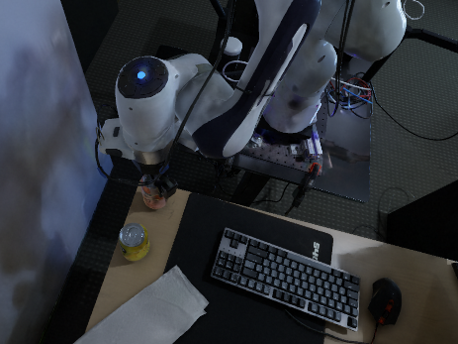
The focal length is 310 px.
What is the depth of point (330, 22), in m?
0.618
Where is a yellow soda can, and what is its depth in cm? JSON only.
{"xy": [135, 237], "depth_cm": 66.3}
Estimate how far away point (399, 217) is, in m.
1.634
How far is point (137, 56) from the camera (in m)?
2.078
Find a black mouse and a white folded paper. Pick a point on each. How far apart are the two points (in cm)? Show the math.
Black mouse: at (388, 304), depth ≈ 73.4 cm
White folded paper: at (150, 312), depth ≈ 70.1 cm
Gap across the image ≈ 56.0 cm
Depth gap = 73.4 − 70.1 = 3.3 cm
Straight-line distance = √(gap across the image² + depth gap²) = √(56.0² + 3.3²) = 56.1 cm
